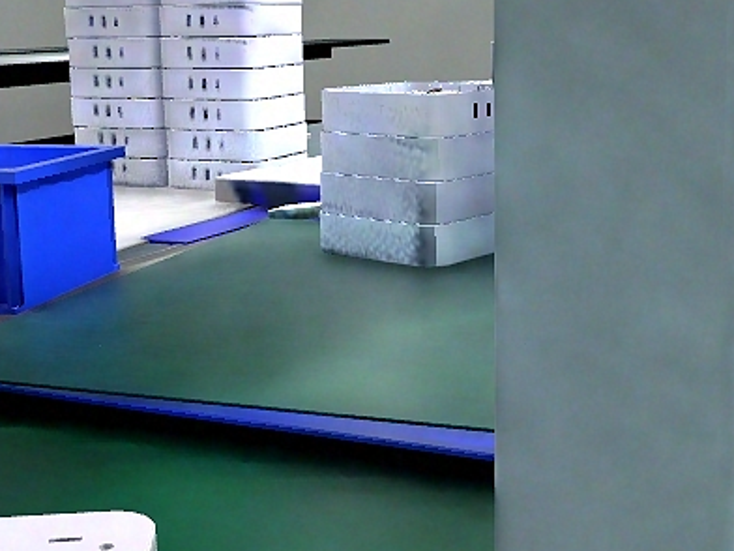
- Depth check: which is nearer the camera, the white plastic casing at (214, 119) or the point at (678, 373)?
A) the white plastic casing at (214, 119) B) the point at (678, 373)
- B)
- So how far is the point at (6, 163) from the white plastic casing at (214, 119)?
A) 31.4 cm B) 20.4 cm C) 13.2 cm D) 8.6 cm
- A)
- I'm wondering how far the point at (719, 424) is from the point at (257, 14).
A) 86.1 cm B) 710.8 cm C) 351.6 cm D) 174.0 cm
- A)
